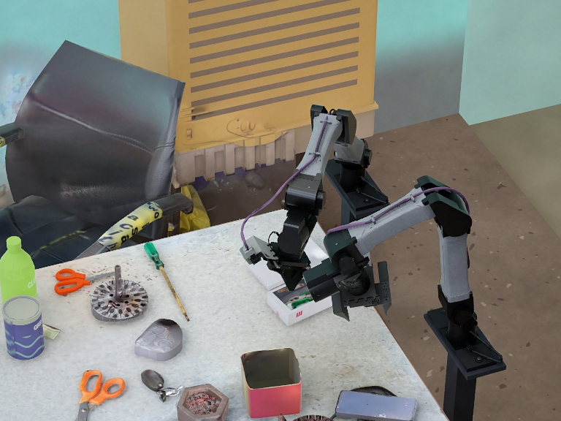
1. Any idea how far the rotor core at x=106, y=309 is from the orange handled scissors at x=96, y=397? Give it in metres.
0.27 m
2. Calculate the distance from the blue-grey rectangular slab at x=360, y=406 to the grey rounded block at x=163, y=330. Give it in metres.
0.49 m
3. From the camera, how far is the blue-grey rectangular slab at x=360, y=406? Give it in metres.
4.10 m
4. From where this photo was taken, how far away is the surface at x=243, y=357? Give it in metres.
4.13 m
5. From where the camera stands, is the grey rounded block at x=163, y=330 or the surface at x=137, y=22 closer?
the grey rounded block at x=163, y=330
6. How much more depth does the surface at x=149, y=142 have than the orange handled scissors at x=96, y=397? Give it in metres.
0.76 m
7. Estimate depth: the surface at x=101, y=402. Give it in metres.
4.13 m
8. How far does the camera sit from the surface at x=55, y=351? Give it in metres.
4.26 m
